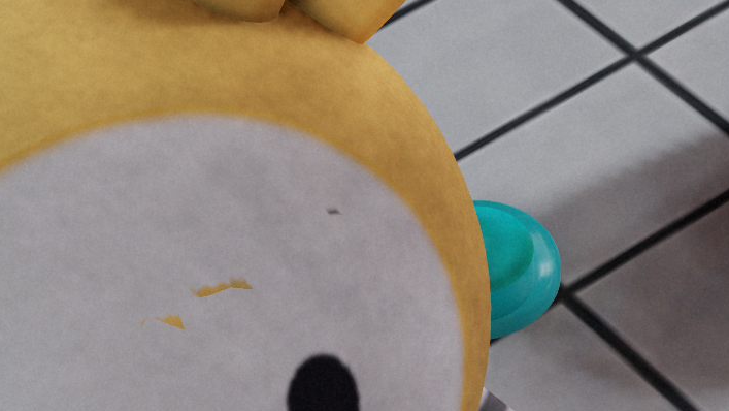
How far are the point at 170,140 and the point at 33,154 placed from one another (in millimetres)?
14

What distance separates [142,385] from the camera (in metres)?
0.266

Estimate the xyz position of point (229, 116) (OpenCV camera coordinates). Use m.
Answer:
(-0.014, -0.009, 0.278)

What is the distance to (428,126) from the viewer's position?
0.306 meters

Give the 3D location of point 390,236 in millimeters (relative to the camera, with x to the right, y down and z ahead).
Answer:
(3, 3, 285)

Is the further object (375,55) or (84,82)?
(375,55)

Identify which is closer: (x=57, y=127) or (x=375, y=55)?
(x=57, y=127)

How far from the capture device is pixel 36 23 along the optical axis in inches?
10.97

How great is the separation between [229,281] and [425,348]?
0.028 metres

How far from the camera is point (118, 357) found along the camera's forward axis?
0.871ft

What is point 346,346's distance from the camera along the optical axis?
0.278m

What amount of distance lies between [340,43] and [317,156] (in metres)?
0.022

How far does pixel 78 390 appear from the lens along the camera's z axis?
0.265m

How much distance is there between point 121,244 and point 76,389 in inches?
0.60

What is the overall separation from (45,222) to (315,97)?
0.118 feet

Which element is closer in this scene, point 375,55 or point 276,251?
point 276,251

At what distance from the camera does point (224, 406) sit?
0.885 feet

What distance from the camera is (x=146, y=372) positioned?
266 mm

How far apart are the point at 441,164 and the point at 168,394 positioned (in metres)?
0.051

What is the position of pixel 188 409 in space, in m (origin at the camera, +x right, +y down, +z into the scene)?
(-0.018, 0.021, 0.268)

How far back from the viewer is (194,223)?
27.0 centimetres
